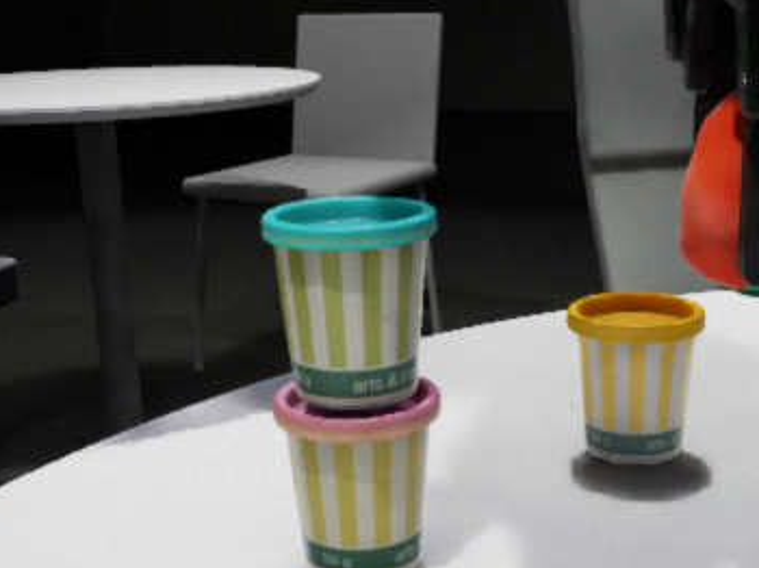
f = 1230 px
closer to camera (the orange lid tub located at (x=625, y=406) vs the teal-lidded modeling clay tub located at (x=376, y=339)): The teal-lidded modeling clay tub
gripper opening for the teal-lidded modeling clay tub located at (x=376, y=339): 4 centimetres
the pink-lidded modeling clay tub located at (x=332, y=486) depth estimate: 36 centimetres
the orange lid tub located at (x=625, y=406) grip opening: 4 centimetres
